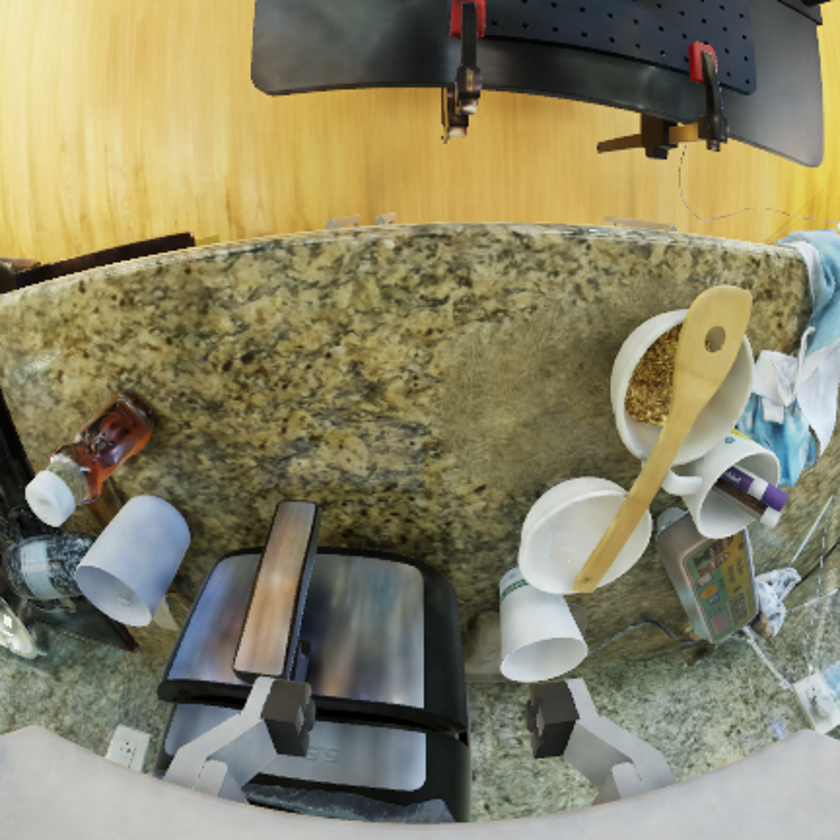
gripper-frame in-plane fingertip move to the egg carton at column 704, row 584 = 31.2cm right / 17.2cm down
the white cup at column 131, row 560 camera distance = 31.5cm
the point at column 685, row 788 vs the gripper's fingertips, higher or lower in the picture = lower
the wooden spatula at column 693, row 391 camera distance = 28.1cm
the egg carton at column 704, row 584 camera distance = 38.3cm
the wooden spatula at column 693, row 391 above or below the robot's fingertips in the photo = above
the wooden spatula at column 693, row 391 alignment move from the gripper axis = 20.0cm right / 5.5cm up
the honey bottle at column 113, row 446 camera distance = 29.4cm
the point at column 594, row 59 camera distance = 27.8cm
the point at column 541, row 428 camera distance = 37.3cm
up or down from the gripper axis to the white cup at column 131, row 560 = down
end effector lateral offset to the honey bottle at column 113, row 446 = 25.3cm left
